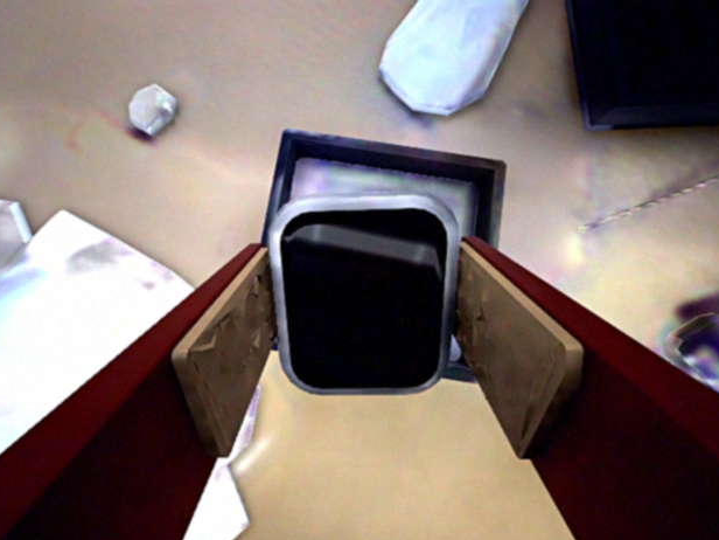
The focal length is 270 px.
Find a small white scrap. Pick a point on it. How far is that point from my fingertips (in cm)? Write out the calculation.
Where the fingertips would meet: at (362, 283), depth ≈ 7.2 cm
Small white scrap: at (149, 111), depth ≈ 19.0 cm
Forward = object depth - fingertip depth = 19.0 - 7.2 = 11.8 cm
Right of the fingertips ≈ -14.1 cm
Down from the fingertips ≈ -12.0 cm
Straight-line distance = √(forward² + right² + down²) = √(11.8² + (-14.1)² + (-12.0)²) = 22.0 cm
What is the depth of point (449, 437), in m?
0.178
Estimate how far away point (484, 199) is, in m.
0.126
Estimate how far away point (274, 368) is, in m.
0.183
